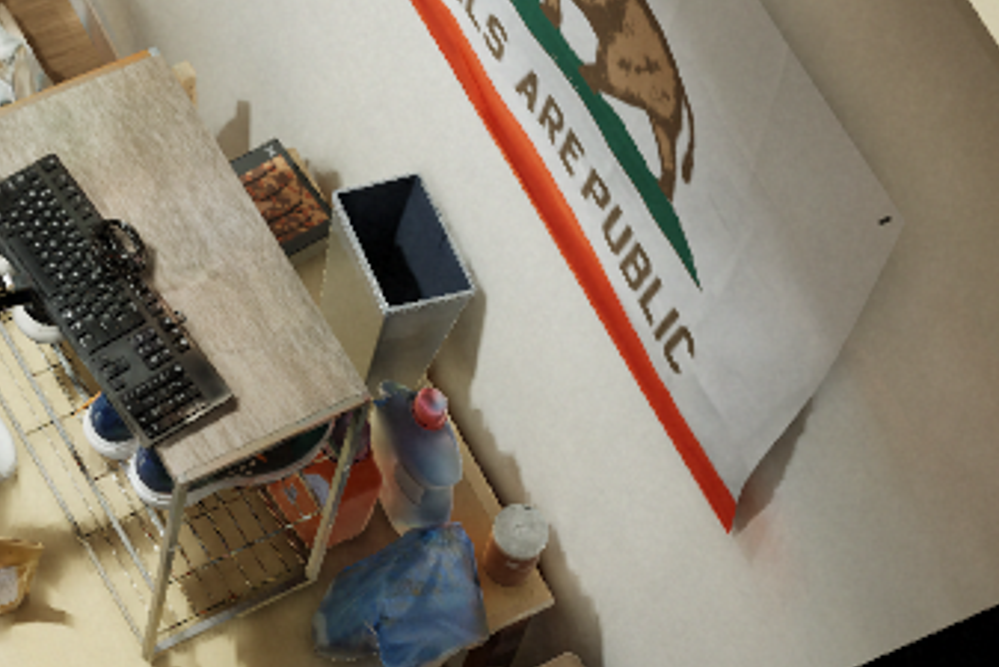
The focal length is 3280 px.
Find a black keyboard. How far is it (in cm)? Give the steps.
Location: (161, 354)
Opposite edges: (59, 328), (145, 266)
Span in pixels = √((145 - 59)² + (328 - 266)²) = 106 px
Actual span ≈ 14.9 cm
Depth = focal length · actual span / span in pixels = 3280 · 14.9 / 106 = 461.1 cm
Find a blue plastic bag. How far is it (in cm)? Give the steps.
Location: (416, 606)
Opposite edges: (332, 657), (477, 569)
Span in pixels = √((477 - 332)² + (657 - 569)²) = 170 px
Actual span ≈ 25.6 cm
Depth = focal length · actual span / span in pixels = 3280 · 25.6 / 170 = 493.9 cm
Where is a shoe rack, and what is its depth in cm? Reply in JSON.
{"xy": [182, 197], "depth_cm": 458.0}
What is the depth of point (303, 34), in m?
5.256
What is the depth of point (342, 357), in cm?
450.1
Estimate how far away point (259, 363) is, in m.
4.476
